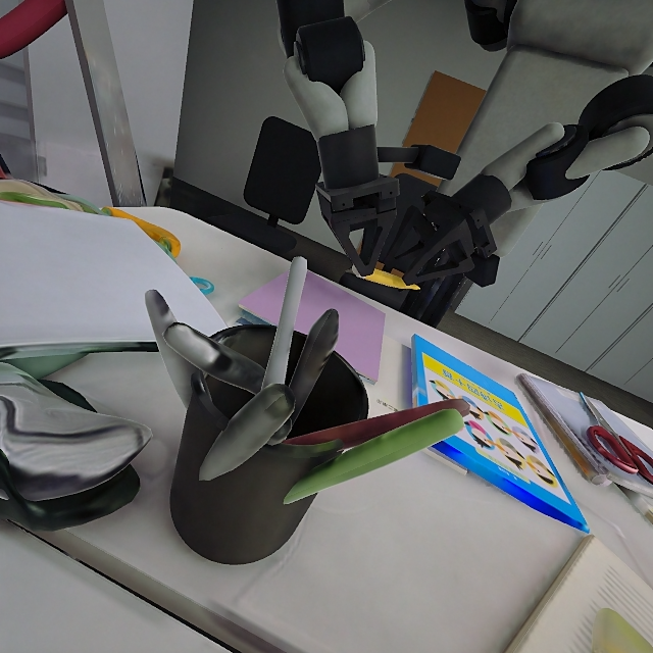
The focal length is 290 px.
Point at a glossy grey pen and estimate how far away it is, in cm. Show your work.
Position in the image: (203, 348)
Edge pixels: (205, 372), (221, 343)
Size in pixels = sqrt((221 - 205)^2 + (372 - 343)^2) = 33 px
Physical size: about 1.2 cm
Distance = focal length * physical size / size in pixels = 290 * 1.2 / 33 = 10.5 cm
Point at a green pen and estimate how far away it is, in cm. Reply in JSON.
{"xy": [409, 438], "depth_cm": 8.7}
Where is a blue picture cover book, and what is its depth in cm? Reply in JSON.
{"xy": [501, 420], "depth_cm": 34.3}
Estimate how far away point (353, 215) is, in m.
0.286
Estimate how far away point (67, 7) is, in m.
0.376
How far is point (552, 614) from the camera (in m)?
0.178
